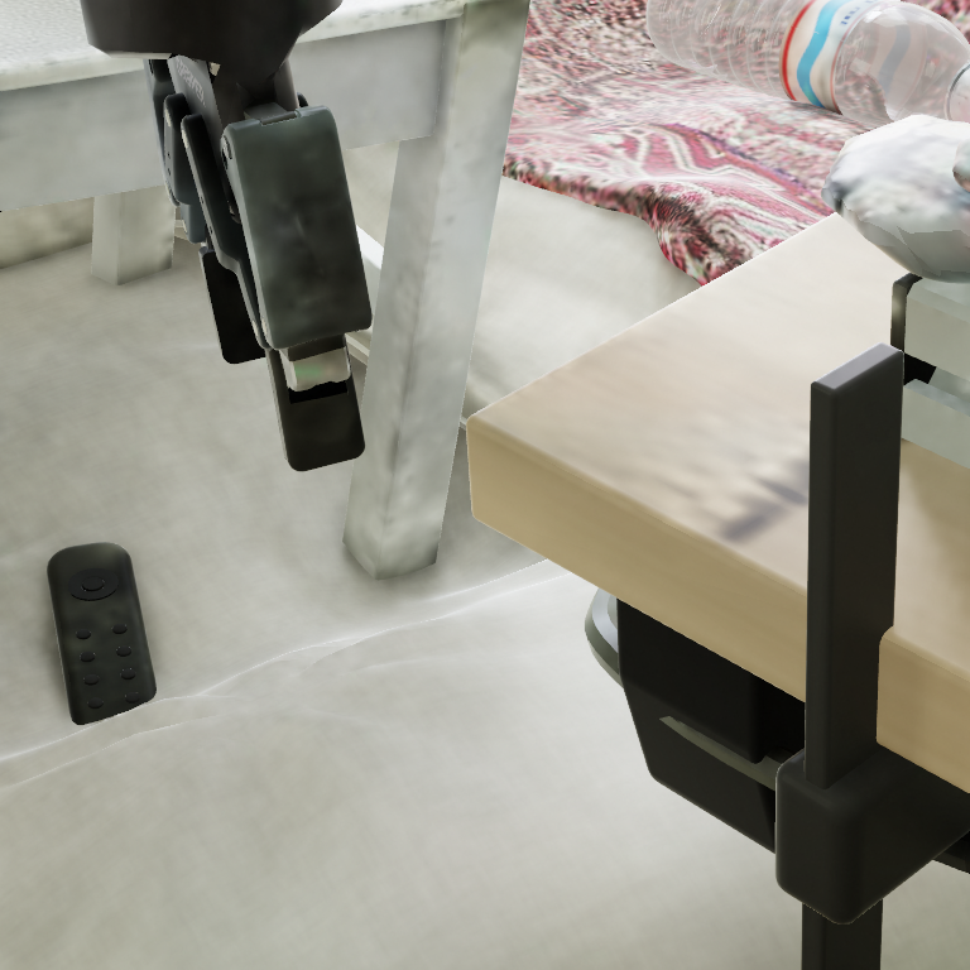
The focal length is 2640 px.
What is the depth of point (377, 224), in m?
1.21
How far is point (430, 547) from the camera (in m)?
1.12
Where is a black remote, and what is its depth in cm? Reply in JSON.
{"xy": [106, 659], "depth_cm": 104.6}
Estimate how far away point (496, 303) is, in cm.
114.9
